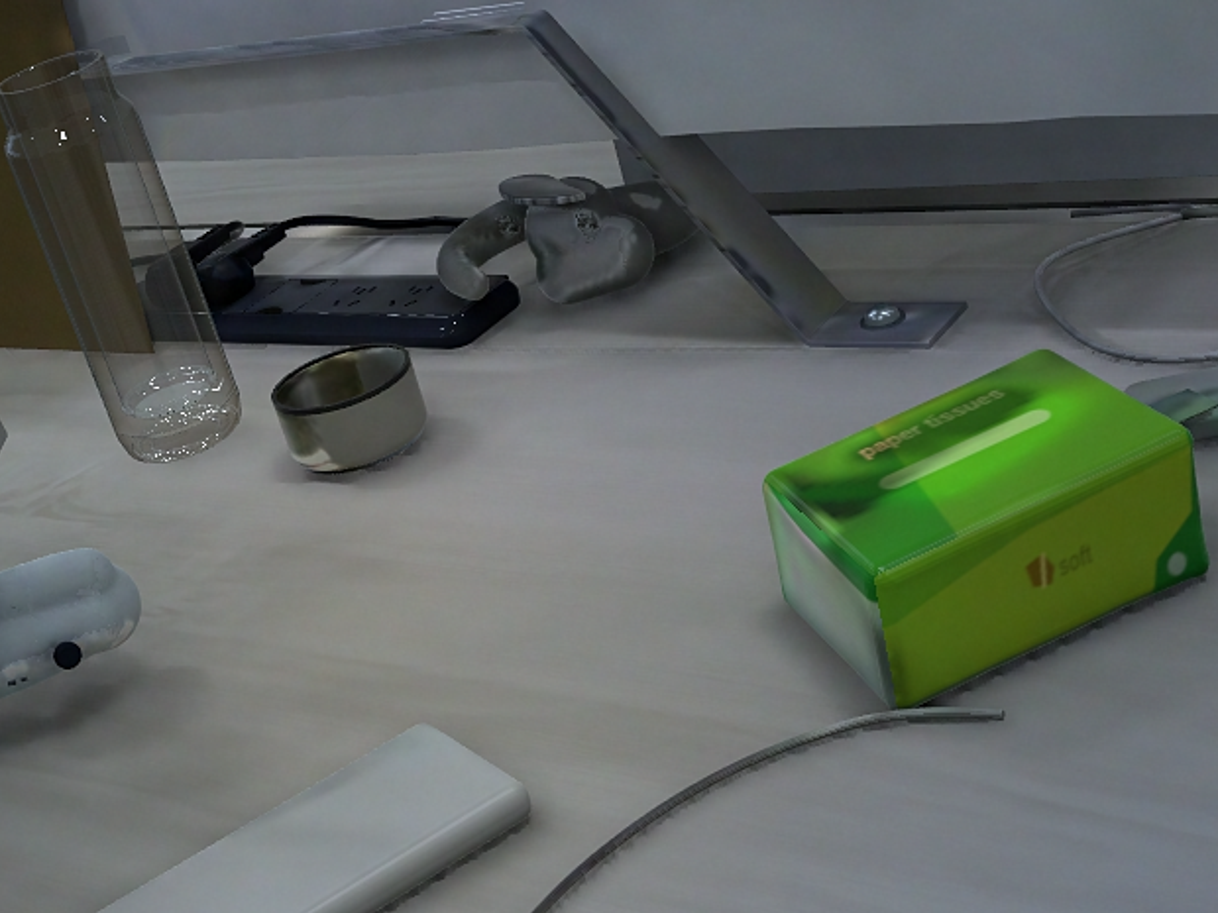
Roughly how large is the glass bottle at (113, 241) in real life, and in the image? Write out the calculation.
True span ≈ 21.1 cm
Edge pixels: (43, 62), (197, 453)
Span in the image = √((197 − 43)² + (453 − 62)²) = 420 px
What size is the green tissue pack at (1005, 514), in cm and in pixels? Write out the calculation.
True span ≈ 14.5 cm
Edge pixels: (795, 610), (1188, 432)
Span in the image = √((1188 − 795)² + (610 − 432)²) = 431 px
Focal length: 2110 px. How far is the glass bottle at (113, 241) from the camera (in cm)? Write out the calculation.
Depth = focal length × true span ÷ span in the image = 2110 × 21.1 ÷ 420 = 106.0 cm
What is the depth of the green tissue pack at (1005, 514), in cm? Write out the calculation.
Depth = focal length × true span ÷ span in the image = 2110 × 14.5 ÷ 431 = 71.0 cm
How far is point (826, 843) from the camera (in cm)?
66.1
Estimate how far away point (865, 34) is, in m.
0.904
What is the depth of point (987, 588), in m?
0.695
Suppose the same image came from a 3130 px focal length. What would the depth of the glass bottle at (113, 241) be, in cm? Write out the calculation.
Depth = focal length × true span ÷ span in the image = 3130 × 21.1 ÷ 420 = 157.2 cm
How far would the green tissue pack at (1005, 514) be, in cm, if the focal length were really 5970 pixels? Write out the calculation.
Depth = focal length × true span ÷ span in the image = 5970 × 14.5 ÷ 431 = 200.8 cm
